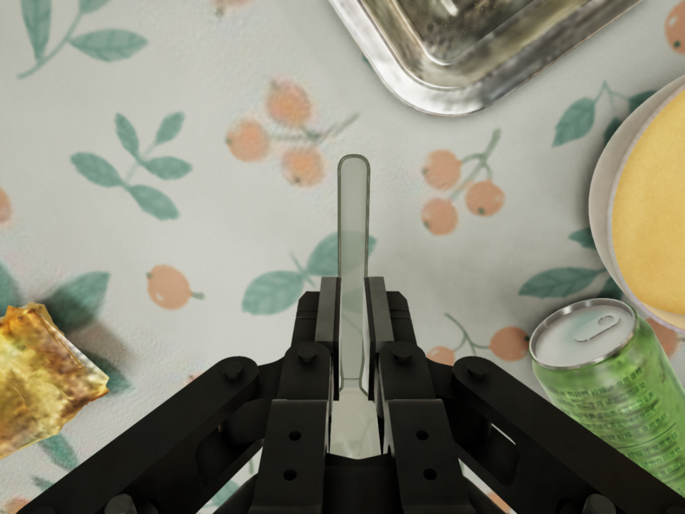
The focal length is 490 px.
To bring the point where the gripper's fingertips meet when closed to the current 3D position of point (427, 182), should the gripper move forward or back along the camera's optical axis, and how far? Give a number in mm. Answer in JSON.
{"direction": "forward", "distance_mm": 81}

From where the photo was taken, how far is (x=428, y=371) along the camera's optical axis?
122mm

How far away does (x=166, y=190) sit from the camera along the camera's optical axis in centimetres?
24.8

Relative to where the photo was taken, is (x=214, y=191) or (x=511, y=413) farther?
(x=214, y=191)

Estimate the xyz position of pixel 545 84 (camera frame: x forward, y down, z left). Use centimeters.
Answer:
(23.3, -8.2, -9.6)

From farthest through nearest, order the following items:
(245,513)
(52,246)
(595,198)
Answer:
(52,246) → (595,198) → (245,513)

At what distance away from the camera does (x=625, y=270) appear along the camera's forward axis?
20.9cm

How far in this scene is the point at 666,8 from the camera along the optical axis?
0.224 m

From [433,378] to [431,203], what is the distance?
0.137 metres

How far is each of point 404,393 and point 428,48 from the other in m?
0.172

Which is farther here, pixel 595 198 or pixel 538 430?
pixel 595 198

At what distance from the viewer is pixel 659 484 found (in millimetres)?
95

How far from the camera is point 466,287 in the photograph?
0.862ft

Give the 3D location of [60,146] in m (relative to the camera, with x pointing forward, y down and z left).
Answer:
(0.242, -0.054, 0.138)

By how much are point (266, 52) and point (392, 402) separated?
0.183m

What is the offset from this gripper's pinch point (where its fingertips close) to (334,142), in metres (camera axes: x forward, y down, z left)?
(0.075, -0.074, 0.007)

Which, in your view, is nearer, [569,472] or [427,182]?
[569,472]

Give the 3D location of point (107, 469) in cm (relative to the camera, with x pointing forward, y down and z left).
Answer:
(9.7, 4.2, 4.6)

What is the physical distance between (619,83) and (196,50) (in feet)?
0.656

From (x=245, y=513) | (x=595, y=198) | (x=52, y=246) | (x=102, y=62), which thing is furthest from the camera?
(x=52, y=246)

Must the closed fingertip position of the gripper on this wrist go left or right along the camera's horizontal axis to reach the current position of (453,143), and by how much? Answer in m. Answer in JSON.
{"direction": "right", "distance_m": 0.051}

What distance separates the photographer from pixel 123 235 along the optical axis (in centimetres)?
25.5

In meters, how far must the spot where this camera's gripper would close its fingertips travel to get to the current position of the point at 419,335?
0.114

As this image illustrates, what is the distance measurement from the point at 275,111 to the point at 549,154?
0.135 meters

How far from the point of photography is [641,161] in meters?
0.200

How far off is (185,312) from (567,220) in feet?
0.676

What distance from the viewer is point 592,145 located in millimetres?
241
